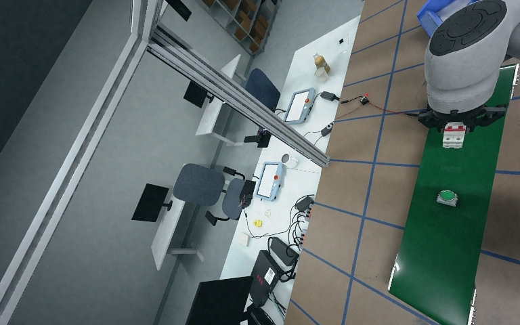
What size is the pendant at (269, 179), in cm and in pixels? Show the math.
True size ≈ 29.8 cm
Opposite edges: (264, 199), (275, 161)
Apparent size = sqrt((275 - 264)^2 + (199 - 161)^2) = 40 px
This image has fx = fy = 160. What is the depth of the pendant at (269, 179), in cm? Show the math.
Depth = focal length * true size / apparent size = 160 * 29.8 / 40 = 119.2 cm
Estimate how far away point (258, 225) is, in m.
1.199
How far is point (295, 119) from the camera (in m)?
1.276
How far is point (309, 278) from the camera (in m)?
0.766
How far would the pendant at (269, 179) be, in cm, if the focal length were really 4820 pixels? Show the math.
Depth = focal length * true size / apparent size = 4820 * 29.8 / 40 = 3590.9 cm
